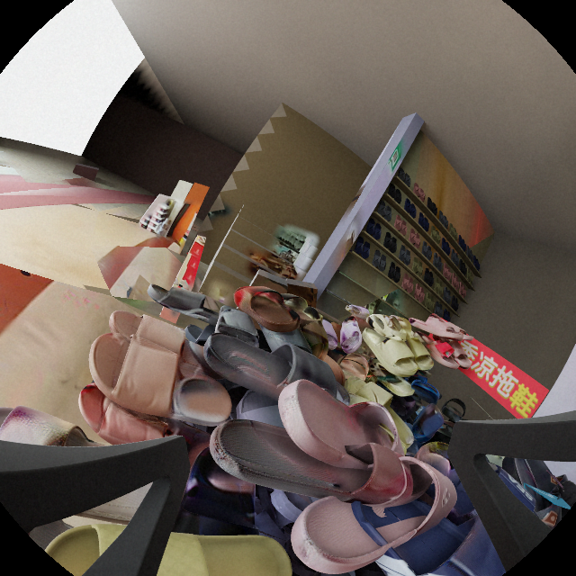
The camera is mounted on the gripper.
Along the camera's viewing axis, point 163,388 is 27cm out.
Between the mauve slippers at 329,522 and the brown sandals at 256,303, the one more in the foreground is the mauve slippers.
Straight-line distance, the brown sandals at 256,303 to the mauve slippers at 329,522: 53cm.
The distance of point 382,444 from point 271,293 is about 48cm.
